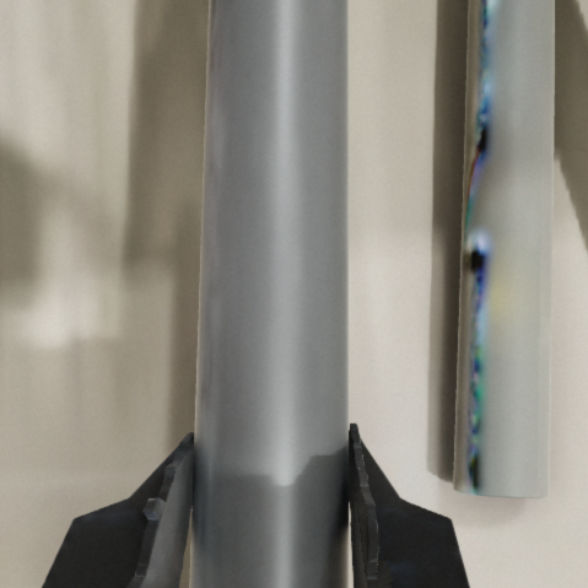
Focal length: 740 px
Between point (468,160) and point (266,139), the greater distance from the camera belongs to point (468,160).
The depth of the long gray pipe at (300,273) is 12.2 centimetres.
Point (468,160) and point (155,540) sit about 13.9 centimetres from each other.
